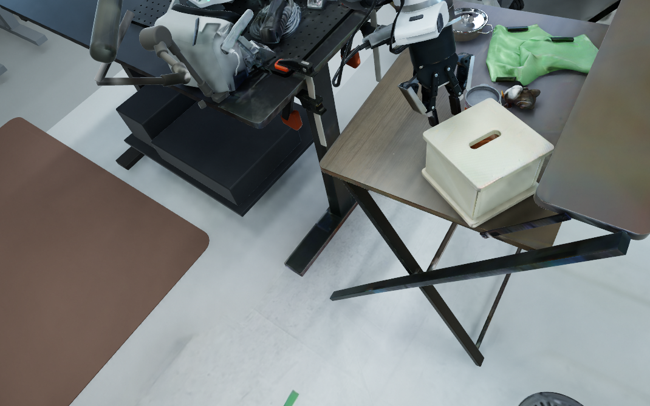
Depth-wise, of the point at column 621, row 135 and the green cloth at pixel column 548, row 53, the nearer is the point at column 621, row 135.
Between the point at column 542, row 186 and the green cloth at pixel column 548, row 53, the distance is 0.45 metres.
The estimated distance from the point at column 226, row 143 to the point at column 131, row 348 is 0.79 metres.
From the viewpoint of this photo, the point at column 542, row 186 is 0.67 metres away.
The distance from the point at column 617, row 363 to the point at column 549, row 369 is 0.18 metres.
